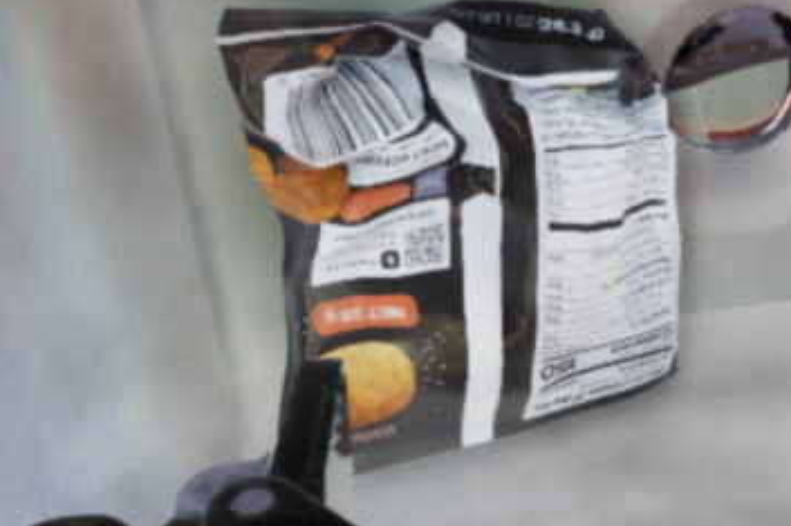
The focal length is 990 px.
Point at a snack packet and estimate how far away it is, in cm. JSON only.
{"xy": [451, 245], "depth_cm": 24.9}
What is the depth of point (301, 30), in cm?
20.7
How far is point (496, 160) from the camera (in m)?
0.243
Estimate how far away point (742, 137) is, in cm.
28.8
